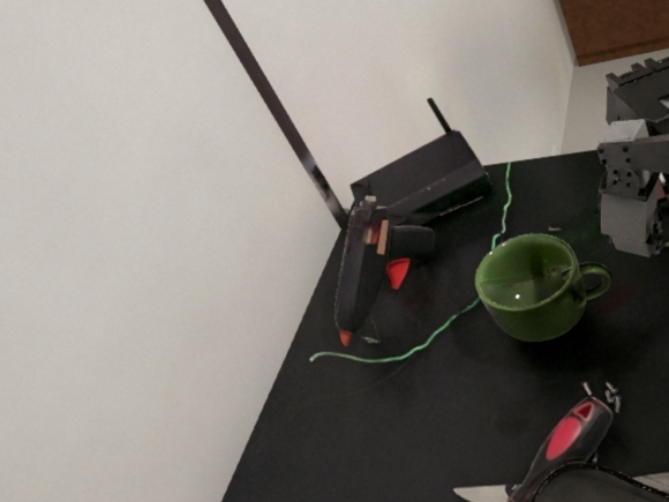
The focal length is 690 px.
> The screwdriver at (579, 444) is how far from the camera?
57 cm
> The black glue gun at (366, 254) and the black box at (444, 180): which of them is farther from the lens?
the black box
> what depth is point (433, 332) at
76 cm
